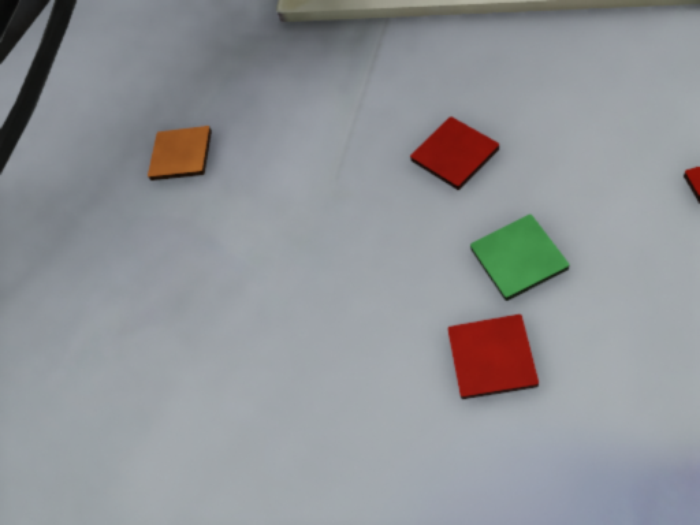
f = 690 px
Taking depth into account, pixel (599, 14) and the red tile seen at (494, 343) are 16 centimetres apart.
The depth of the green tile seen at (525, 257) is 24 centimetres.
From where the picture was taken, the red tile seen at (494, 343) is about 22 centimetres away.
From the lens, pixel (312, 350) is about 24 centimetres away.
